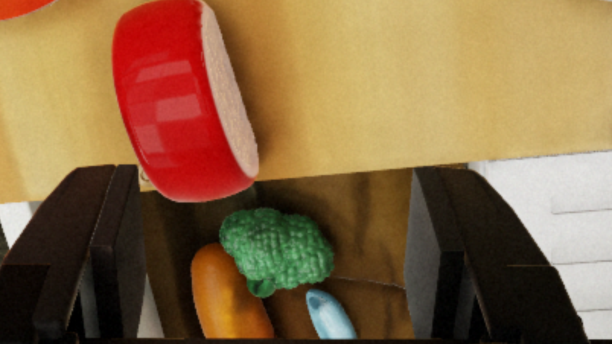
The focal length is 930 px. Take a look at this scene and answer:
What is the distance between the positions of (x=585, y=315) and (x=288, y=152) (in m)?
0.105

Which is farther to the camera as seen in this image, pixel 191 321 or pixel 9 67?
pixel 191 321

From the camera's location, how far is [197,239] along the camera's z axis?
0.429m

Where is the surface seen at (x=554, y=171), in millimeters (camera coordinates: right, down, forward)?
(70, 0, 267)

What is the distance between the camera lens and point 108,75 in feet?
0.864

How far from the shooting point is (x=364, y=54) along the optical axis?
0.255 meters

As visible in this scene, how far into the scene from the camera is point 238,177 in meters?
0.249

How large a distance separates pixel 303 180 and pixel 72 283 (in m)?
0.264

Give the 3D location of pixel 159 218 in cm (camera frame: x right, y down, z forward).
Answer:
(-6.3, 2.0, 39.9)

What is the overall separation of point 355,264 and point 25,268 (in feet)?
0.912

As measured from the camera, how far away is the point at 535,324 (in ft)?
0.414

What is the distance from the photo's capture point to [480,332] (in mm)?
140

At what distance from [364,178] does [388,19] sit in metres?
0.135

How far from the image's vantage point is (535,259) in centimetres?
13.9

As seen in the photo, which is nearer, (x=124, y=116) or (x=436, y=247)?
(x=436, y=247)

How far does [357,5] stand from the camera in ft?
0.815

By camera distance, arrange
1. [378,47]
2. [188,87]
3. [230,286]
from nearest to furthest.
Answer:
[188,87] < [378,47] < [230,286]
